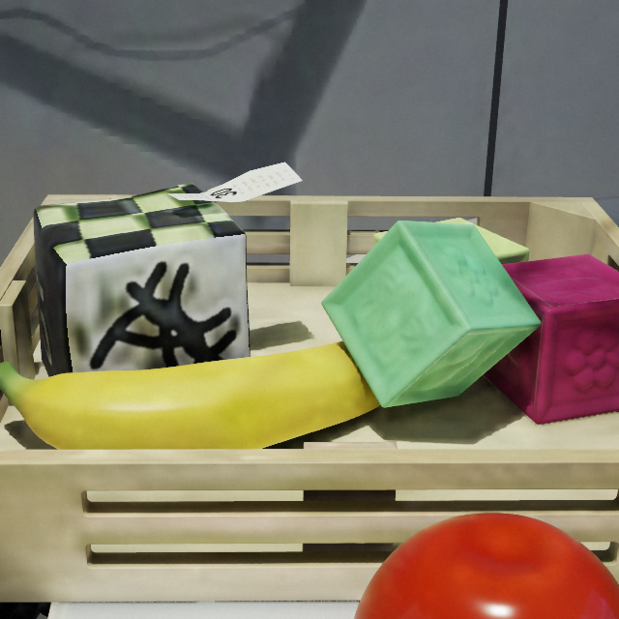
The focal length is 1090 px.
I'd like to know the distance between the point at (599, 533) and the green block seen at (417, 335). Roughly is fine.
They're about 11 cm apart.
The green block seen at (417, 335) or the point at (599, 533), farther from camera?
The green block seen at (417, 335), it's more distant.
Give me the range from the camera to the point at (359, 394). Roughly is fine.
I'd say 45 cm.
